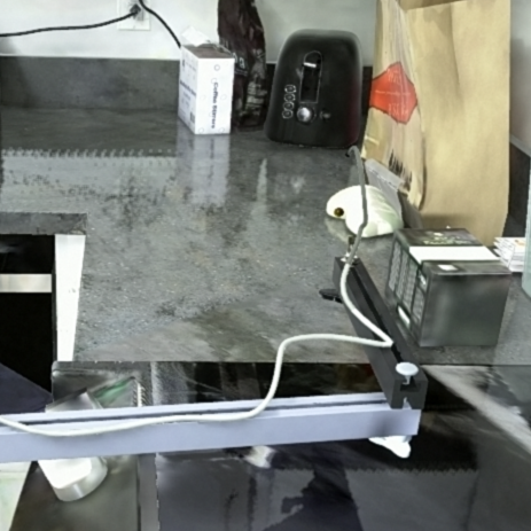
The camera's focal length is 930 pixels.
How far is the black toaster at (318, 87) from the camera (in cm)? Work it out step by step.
Actual span ≈ 17.0 cm
Endpoints: (273, 83), (362, 91)
Apparent span = √((362 - 273)² + (91 - 83)²) = 89 px
Depth = focal length · actual span / apparent span = 930 · 17.0 / 89 = 177.6 cm
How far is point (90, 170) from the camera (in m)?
1.525
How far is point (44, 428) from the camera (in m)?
0.647
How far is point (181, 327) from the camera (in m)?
1.020
